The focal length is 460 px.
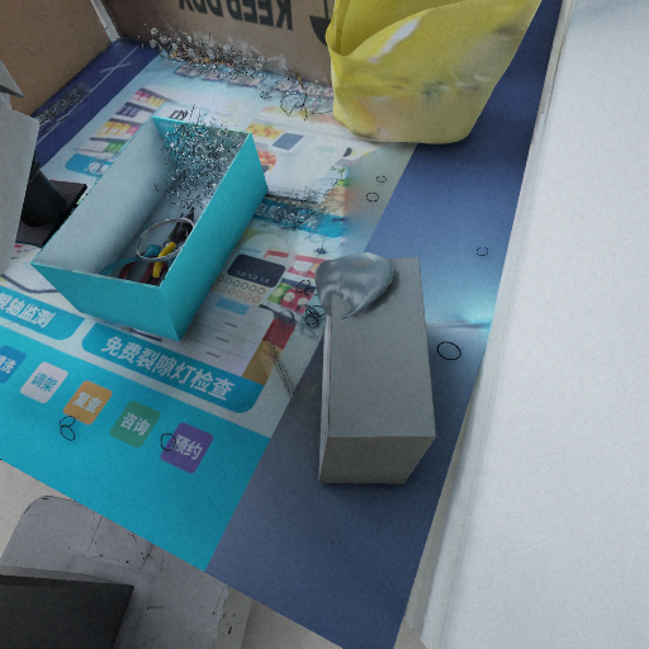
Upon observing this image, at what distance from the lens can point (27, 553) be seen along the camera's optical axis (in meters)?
0.955

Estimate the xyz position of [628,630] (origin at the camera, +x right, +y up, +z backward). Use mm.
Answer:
(141, -142, -214)

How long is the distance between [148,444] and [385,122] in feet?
1.751

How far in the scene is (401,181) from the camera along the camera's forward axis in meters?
0.669

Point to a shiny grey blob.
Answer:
(337, 274)

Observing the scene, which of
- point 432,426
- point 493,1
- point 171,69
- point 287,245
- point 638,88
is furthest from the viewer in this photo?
point 171,69

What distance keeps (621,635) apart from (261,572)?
0.993 ft

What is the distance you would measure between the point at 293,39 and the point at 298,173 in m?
0.257

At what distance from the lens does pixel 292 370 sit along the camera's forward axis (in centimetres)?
53.2

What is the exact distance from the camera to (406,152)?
2.297ft

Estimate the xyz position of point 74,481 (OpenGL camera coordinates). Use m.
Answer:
(-0.270, -0.169, -0.497)

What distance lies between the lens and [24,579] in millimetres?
640

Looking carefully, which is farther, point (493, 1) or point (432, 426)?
point (493, 1)

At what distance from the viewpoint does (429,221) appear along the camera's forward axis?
0.624 meters

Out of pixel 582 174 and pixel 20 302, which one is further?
pixel 20 302

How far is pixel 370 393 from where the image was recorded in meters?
0.381

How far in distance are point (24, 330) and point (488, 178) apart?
2.195ft

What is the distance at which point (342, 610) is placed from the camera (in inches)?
15.90

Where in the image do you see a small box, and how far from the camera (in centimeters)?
(370, 425), 36.7 centimeters
